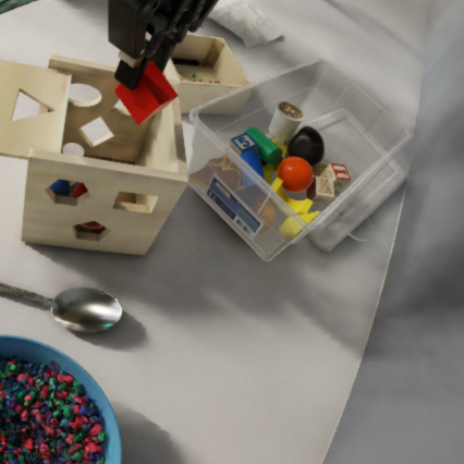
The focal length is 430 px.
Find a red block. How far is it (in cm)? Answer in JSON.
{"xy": [154, 88], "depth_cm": 34.7}
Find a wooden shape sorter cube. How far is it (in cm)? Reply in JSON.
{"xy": [133, 150], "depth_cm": 52.7}
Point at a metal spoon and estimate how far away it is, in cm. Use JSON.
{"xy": [77, 306], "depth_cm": 40.8}
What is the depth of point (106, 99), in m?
0.453
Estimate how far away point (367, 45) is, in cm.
117.3
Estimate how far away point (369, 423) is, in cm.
38.0
